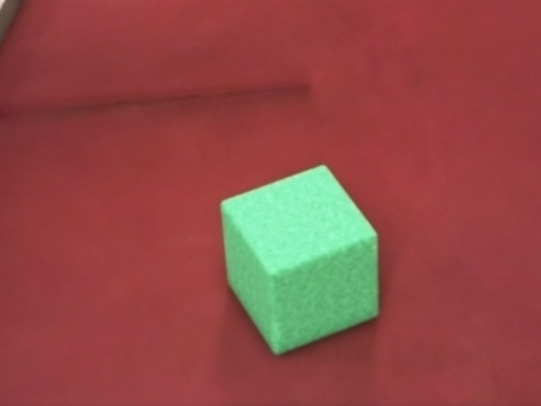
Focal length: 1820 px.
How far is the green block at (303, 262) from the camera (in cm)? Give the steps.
True size ≈ 7.8 cm
Opposite edges: (273, 183), (331, 333)
Size in pixels = √((331 - 273)² + (333 - 183)²) = 161 px
Distance = focal length · true size / size in pixels = 1820 · 7.8 / 161 = 88.2 cm
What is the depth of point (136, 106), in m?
1.022
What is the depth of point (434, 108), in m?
1.007
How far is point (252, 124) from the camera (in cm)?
100.6
